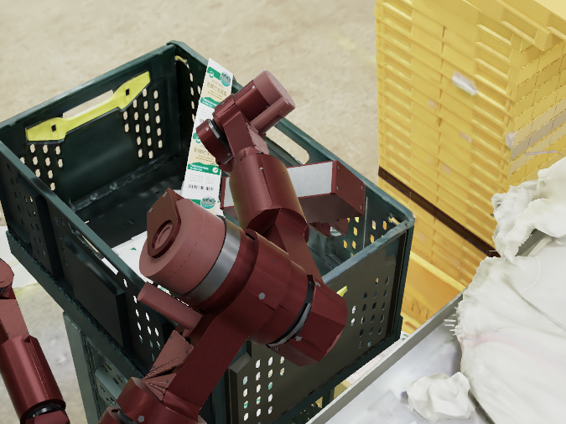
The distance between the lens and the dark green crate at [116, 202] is 187cm.
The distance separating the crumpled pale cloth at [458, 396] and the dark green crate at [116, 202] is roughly 82cm.
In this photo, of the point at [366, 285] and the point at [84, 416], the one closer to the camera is the point at [366, 285].
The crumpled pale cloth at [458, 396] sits 133cm from the camera.
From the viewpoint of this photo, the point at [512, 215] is 151cm away.
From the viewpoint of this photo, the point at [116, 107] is 175cm away.
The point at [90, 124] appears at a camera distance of 173cm.
